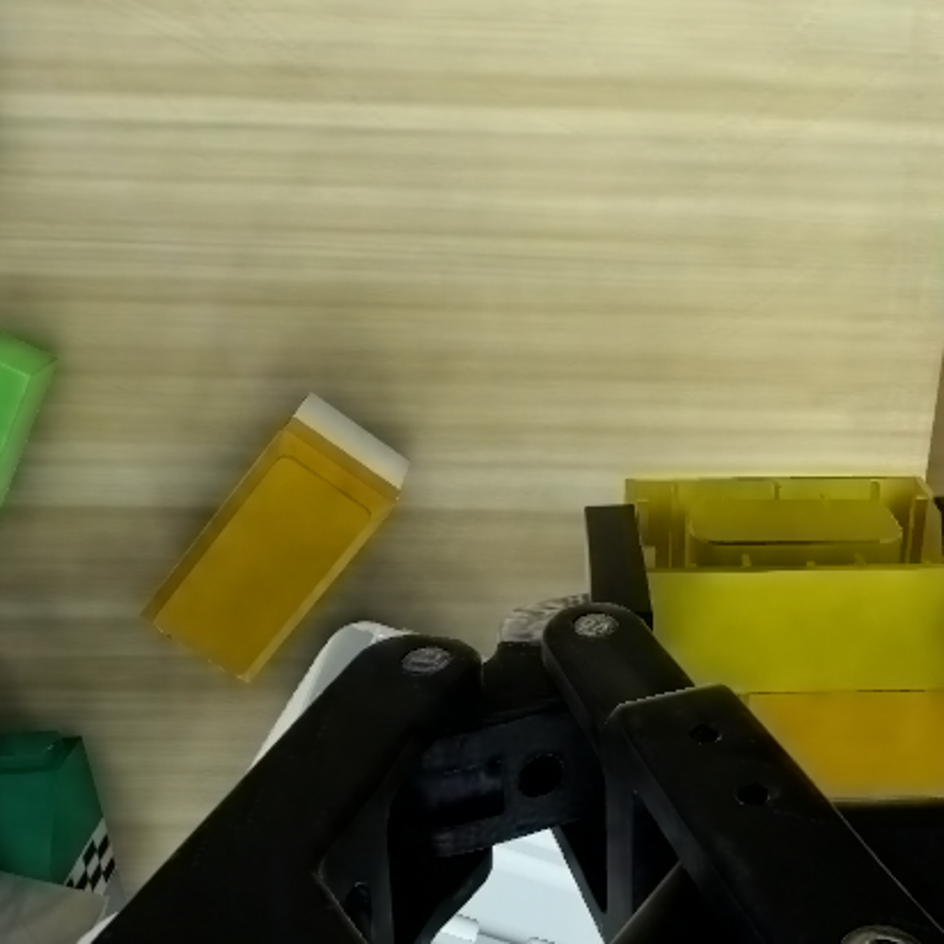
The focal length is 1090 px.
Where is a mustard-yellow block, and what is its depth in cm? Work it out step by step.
Pixel: (269, 537)
Endpoints: (195, 652), (365, 431)
Apparent size = √((365 − 195)² + (652 − 431)²) = 279 px
Actual size ≈ 6.9 cm
Depth = focal length × actual size / apparent size = 1090 × 6.9 / 279 = 27.0 cm
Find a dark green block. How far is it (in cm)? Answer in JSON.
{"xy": [19, 784], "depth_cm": 30.1}
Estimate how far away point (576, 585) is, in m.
0.309
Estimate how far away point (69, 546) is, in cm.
29.7
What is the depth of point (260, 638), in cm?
27.1
